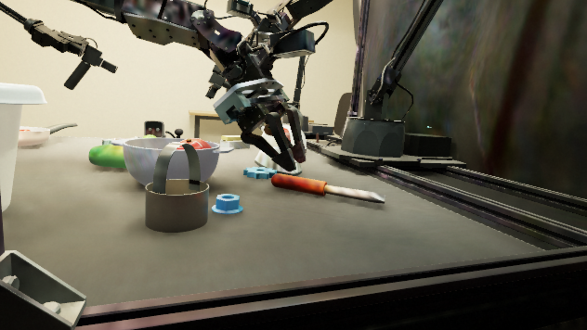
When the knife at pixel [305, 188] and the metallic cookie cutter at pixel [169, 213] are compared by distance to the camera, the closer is the metallic cookie cutter.
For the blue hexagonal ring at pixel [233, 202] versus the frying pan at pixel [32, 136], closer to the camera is the blue hexagonal ring.
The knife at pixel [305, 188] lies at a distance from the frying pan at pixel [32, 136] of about 21 in.
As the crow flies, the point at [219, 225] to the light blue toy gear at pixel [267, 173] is 8 in.
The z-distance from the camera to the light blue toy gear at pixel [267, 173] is 19 in.
